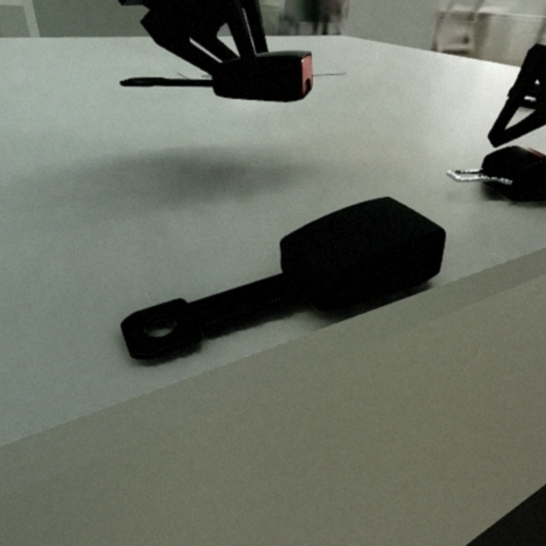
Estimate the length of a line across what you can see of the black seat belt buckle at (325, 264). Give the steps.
Physical span ~ 15.6 cm
Edge pixels: (121, 333), (441, 226)
Apparent span = sqrt((441 - 121)**2 + (333 - 226)**2) = 337 px
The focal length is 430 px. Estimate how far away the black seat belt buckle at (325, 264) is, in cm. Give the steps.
Distance = focal length * physical span / apparent span = 430 * 15.6 / 337 = 19.9 cm
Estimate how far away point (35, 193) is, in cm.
30.8
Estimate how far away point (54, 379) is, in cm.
16.8
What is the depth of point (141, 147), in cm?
40.4
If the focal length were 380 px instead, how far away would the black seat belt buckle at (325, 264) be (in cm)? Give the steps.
Distance = focal length * physical span / apparent span = 380 * 15.6 / 337 = 17.6 cm
